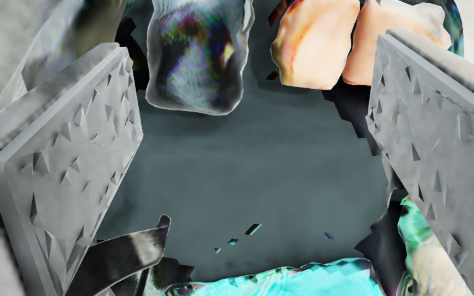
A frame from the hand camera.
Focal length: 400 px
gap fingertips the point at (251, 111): 24 centimeters
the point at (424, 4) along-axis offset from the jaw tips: 23 centimeters
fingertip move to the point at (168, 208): left: 6 centimeters; down: 17 centimeters; forward: 18 centimeters
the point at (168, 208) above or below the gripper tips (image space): below
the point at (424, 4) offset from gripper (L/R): right: 13 centimeters
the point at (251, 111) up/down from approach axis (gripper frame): down: 10 centimeters
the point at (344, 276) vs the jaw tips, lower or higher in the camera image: lower
